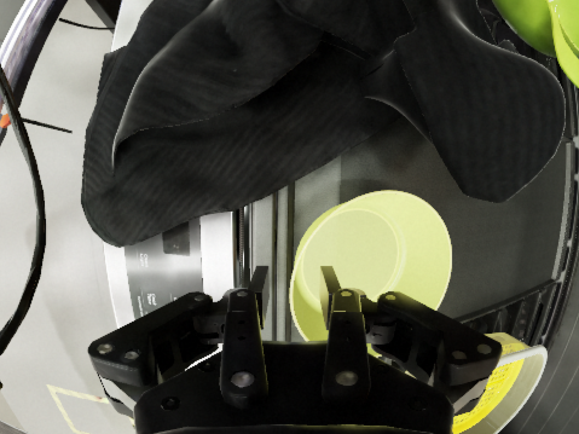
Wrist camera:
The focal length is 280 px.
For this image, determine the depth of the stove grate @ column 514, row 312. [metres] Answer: 0.286
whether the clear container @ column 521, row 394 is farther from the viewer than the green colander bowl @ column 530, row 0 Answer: Yes
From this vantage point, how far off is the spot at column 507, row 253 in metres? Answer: 0.255
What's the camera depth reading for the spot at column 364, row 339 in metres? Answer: 0.077
